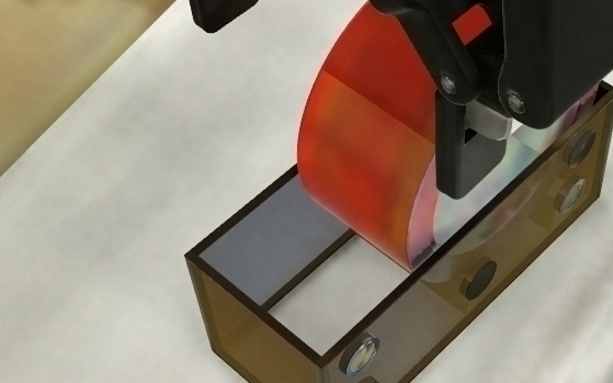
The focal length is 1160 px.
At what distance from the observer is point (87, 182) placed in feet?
1.496

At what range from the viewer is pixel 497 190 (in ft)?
1.342

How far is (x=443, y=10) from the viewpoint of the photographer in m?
0.245

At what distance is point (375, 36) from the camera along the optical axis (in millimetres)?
347

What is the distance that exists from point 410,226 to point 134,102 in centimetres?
17.4

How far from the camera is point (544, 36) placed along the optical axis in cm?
22.0

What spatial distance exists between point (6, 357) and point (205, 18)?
0.156 m

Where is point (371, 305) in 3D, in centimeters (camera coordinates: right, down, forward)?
(2.3, 4.1, 41.6)

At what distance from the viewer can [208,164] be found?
462 mm

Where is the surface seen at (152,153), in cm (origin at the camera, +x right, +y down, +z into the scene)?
(-6.1, -1.5, 46.5)

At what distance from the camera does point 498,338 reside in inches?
15.86

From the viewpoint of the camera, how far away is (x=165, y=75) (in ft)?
1.601

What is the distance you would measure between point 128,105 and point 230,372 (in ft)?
0.430

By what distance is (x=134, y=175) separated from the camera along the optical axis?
458 millimetres

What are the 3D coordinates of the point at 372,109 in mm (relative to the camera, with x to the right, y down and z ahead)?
(19, -24, 344)
